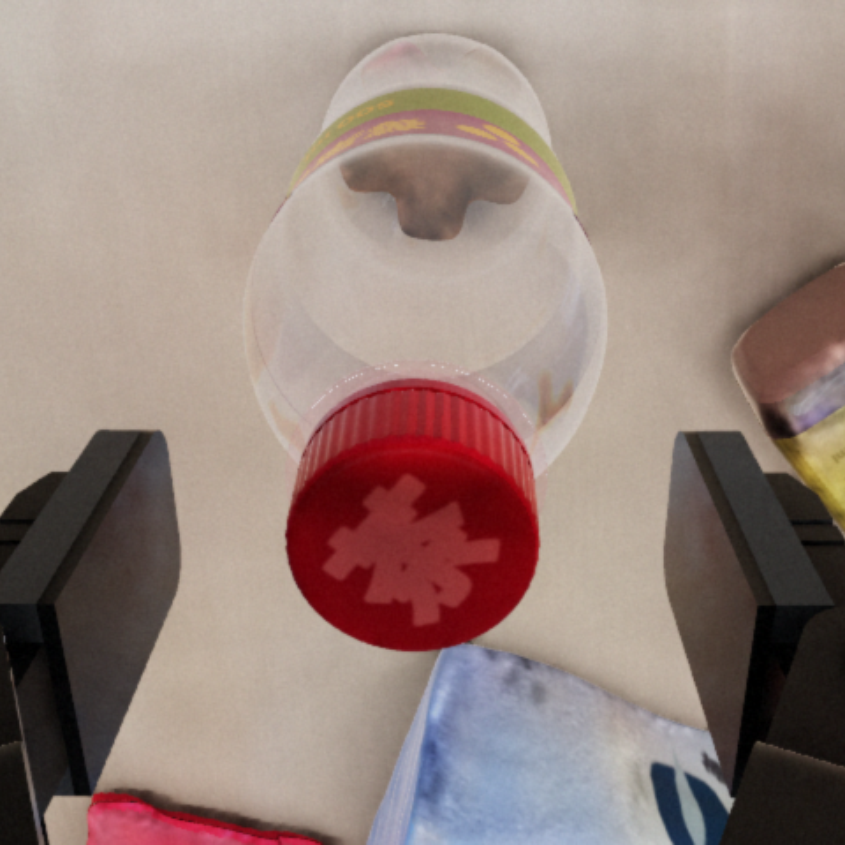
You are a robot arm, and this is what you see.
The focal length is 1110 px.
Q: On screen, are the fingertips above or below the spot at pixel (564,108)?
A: The fingertips appear below the spot at pixel (564,108) in the photo.
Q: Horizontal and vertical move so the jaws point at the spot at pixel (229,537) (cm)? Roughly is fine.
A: Move 8 cm to the left and 15 cm down.
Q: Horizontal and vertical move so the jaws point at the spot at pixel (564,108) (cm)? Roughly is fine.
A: Move 4 cm to the right and 1 cm up.
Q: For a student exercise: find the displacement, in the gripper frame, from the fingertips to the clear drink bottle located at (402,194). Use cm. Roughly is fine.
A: 0 cm to the left, 3 cm up and 5 cm forward in the gripper frame.
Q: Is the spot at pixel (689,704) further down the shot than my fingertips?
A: Yes.
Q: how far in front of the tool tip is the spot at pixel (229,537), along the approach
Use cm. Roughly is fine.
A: 23 cm from the fingertips.
